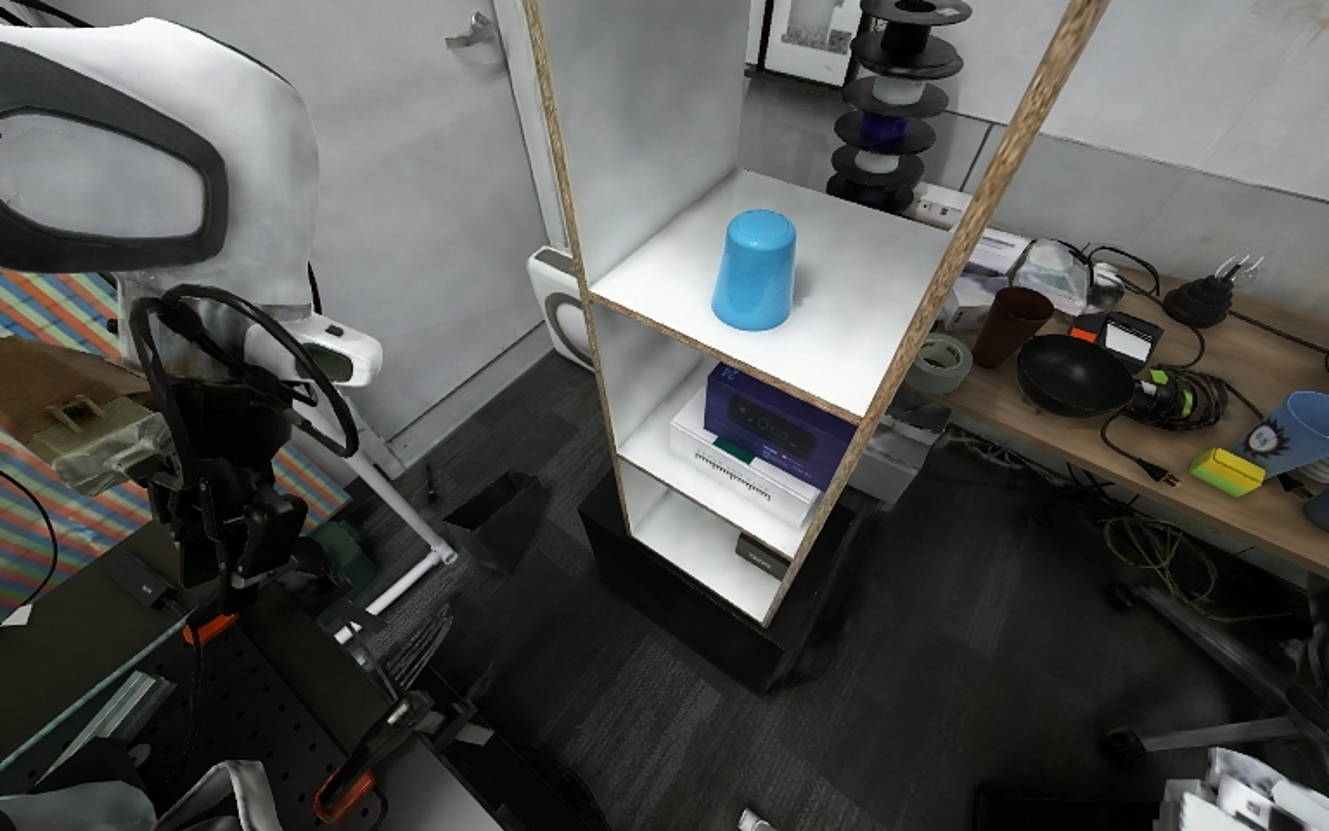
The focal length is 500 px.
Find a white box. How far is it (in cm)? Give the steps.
Position in the image: (753, 485)
Endpoints: (682, 409), (800, 524)
Size in the image = sqrt((800 - 682)^2 + (524 - 409)^2) = 165 px
Physical size ≈ 21.6 cm
Distance from the camera = focal length * physical size / size in the image = 500 * 21.6 / 165 = 65.5 cm
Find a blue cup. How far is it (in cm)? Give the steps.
Position in the image: (753, 248)
Endpoints: (749, 332), (758, 209)
Size in the image = sqrt((758 - 749)^2 + (332 - 209)^2) = 123 px
Physical size ≈ 10.4 cm
Distance from the camera = focal length * physical size / size in the image = 500 * 10.4 / 123 = 42.3 cm
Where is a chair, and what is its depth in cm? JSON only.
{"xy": [1310, 714], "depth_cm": 77.4}
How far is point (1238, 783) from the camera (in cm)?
61.5
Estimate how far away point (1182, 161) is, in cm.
97.1
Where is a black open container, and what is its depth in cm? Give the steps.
Position in the image: (500, 518)
Endpoints: (469, 553), (541, 488)
Size in the image = sqrt((541 - 469)^2 + (553 - 488)^2) = 97 px
Physical size ≈ 26.3 cm
Distance from the camera = focal length * physical size / size in the image = 500 * 26.3 / 97 = 135.6 cm
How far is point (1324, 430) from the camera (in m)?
0.715
